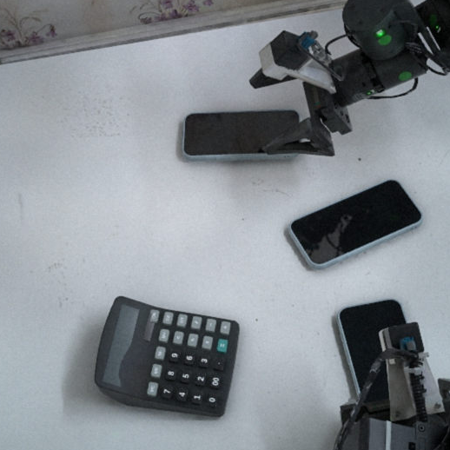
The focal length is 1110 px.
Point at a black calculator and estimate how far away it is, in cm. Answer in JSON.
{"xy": [200, 363], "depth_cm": 120.0}
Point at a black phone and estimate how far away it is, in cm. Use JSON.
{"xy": [377, 208], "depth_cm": 131.4}
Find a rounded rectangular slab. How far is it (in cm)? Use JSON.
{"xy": [209, 157], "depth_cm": 137.9}
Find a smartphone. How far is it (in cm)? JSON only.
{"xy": [236, 136], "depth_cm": 139.5}
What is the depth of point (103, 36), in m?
1.59
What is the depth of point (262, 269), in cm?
128.7
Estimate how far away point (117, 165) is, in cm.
139.6
